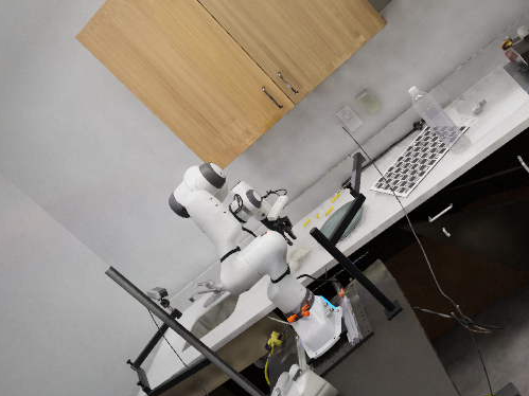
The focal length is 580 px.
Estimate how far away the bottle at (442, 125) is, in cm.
208.0
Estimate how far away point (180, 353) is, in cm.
275.1
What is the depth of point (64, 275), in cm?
304.9
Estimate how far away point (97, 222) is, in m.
3.036
